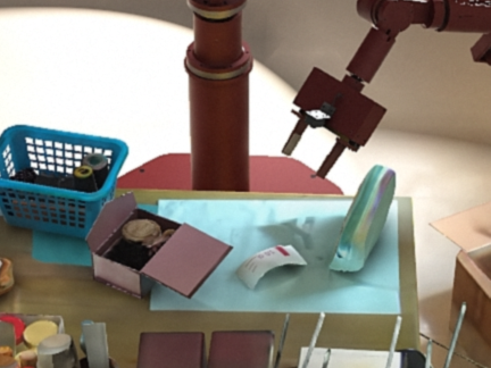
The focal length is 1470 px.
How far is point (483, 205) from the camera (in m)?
3.405
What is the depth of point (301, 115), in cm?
247.6
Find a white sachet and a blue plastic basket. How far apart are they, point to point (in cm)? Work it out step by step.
White sachet: at (264, 260), depth ≈ 250.2 cm
Blue plastic basket: at (93, 210), depth ≈ 256.3 cm
Difference in the image plane ≈ 30.2 cm
Depth difference = 256.3 − 250.2 = 6.1 cm
Straight-line distance = √(difference in the image plane² + depth difference²) = √(30.2² + 6.1²) = 30.8 cm
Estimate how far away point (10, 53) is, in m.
4.449
